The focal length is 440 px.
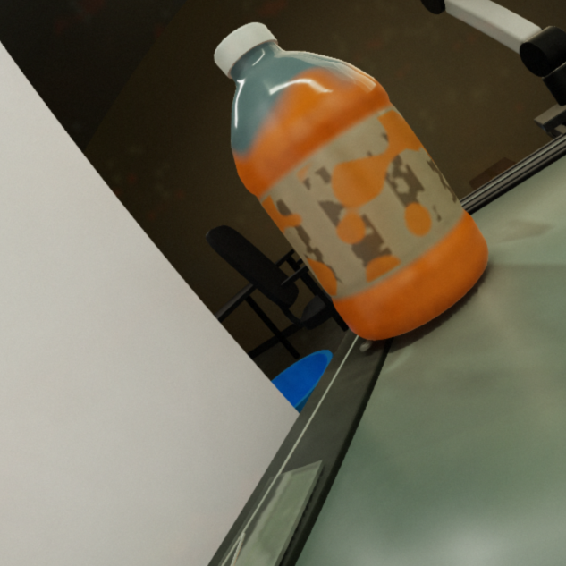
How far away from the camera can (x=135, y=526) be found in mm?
179

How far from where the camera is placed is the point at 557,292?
0.180 m

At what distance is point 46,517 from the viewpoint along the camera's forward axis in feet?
0.505

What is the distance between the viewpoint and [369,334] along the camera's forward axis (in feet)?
0.906

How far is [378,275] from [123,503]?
0.598 feet

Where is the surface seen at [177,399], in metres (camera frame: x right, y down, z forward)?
(-0.059, 0.063, 0.235)

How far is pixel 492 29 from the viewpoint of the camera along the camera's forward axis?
48.7 cm

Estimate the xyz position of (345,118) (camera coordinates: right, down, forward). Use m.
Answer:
(0.034, -0.091, 0.233)

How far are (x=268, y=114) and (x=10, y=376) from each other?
0.630ft

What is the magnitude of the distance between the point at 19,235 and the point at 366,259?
0.196 meters

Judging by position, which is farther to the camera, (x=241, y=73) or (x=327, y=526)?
(x=241, y=73)

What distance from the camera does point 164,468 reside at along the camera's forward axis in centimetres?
20.6

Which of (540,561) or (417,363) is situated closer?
(540,561)

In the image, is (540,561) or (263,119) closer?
(540,561)

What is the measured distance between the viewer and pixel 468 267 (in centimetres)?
24.6

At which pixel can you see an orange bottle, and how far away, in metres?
(392,257), 0.244 metres

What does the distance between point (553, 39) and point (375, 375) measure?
0.489 meters

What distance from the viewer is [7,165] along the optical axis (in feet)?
0.750
